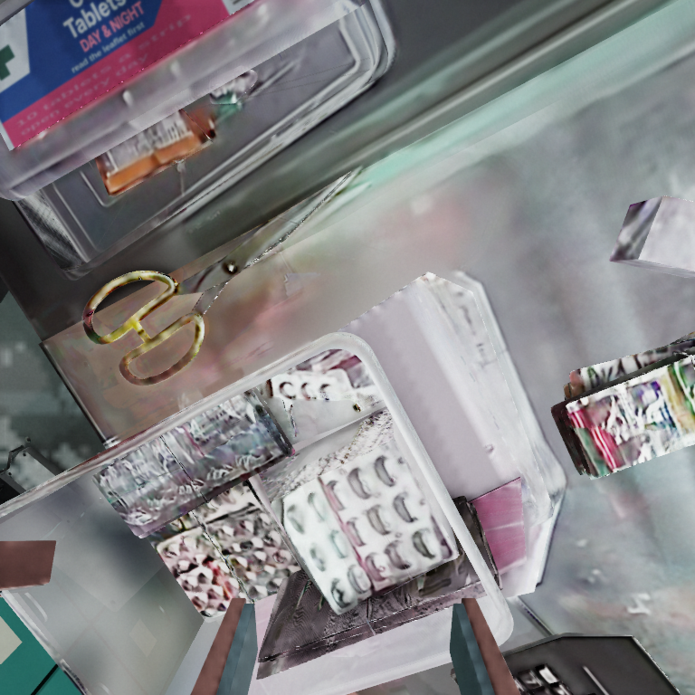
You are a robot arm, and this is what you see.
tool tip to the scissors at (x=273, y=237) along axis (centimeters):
12.9
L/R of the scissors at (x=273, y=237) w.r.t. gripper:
left
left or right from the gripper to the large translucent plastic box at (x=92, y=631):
left
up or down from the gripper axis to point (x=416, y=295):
up
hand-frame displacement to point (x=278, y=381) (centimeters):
4.6 to the left; 4.1 up; 11.5 forward
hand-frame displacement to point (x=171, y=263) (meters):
0.118 to the left; 0.114 up; 0.141 forward
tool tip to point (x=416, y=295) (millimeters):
155
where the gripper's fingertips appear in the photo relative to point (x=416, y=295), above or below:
below
